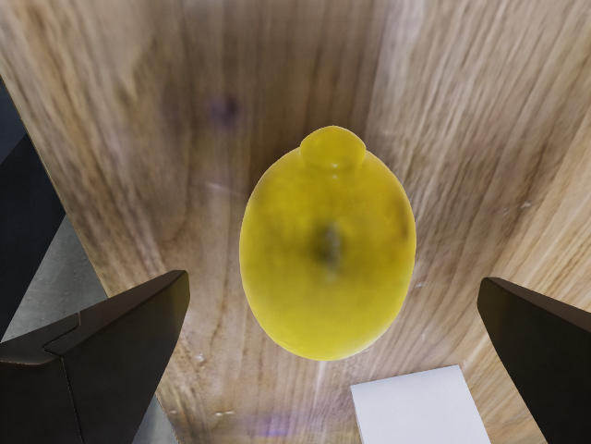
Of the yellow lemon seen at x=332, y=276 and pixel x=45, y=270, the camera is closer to the yellow lemon seen at x=332, y=276.
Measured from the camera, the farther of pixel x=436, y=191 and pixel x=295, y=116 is pixel x=436, y=191.
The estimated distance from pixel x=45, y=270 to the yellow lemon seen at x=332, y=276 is 1174 millimetres.
